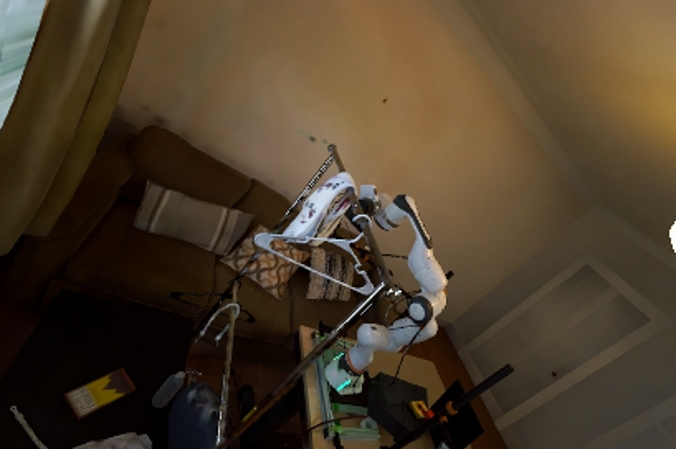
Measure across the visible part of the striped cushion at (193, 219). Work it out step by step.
True span ≈ 27.1 cm
Endpoints: (186, 242), (199, 201)
Span in pixels = √((199 − 186)² + (242 − 201)²) = 43 px
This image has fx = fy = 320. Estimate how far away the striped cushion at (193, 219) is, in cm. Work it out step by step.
Distance from the camera = focal length × true span / span in pixels = 320 × 27.1 / 43 = 201.7 cm
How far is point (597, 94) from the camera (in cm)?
185.6
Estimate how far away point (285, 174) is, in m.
2.625
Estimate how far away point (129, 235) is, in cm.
176.0
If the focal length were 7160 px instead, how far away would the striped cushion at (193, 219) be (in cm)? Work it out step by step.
Distance from the camera = focal length × true span / span in pixels = 7160 × 27.1 / 43 = 4512.5 cm
